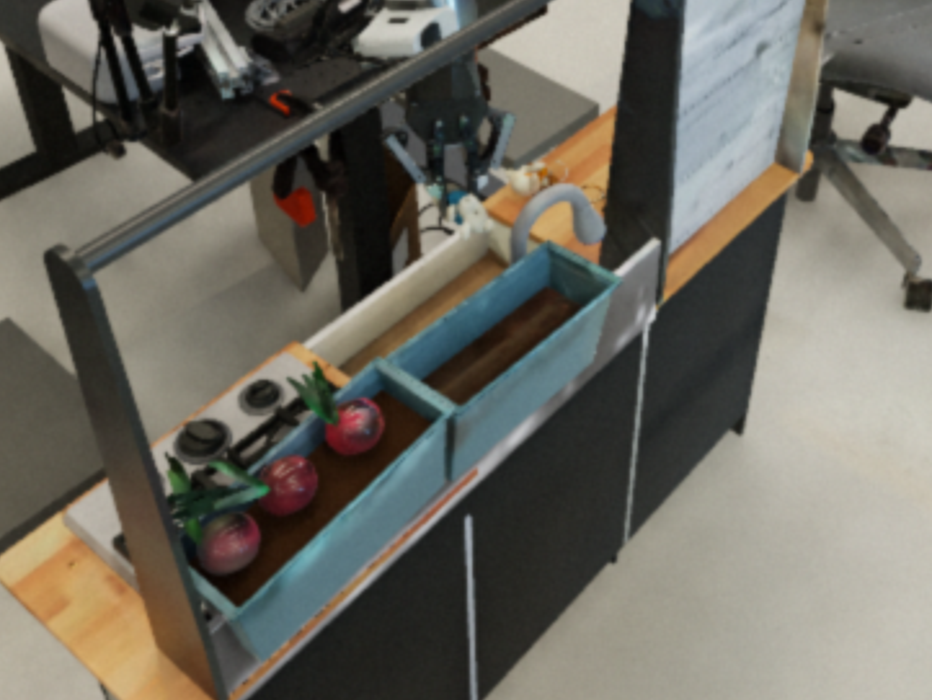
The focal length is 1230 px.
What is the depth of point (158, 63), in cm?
154.7
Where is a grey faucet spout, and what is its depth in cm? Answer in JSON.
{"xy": [527, 218], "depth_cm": 132.3}
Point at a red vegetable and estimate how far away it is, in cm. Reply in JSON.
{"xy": [295, 489], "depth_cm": 106.3}
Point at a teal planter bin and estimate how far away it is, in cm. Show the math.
Position in the image: (522, 347)
Edge pixels: (444, 400), (616, 275)
Span in the image = √((616 - 444)² + (400 - 275)²) = 213 px
True span ≈ 22.8 cm
Depth = focal length · true span / span in the image = 1230 · 22.8 / 213 = 131.7 cm
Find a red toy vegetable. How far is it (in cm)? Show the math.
Position in the image: (347, 422)
Edge pixels: (312, 363), (369, 449)
Span in the image = √((369 - 312)² + (449 - 363)²) = 103 px
True span ≈ 9.3 cm
Depth = focal length · true span / span in the image = 1230 · 9.3 / 103 = 111.1 cm
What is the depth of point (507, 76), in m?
2.858
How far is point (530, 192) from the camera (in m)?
1.649
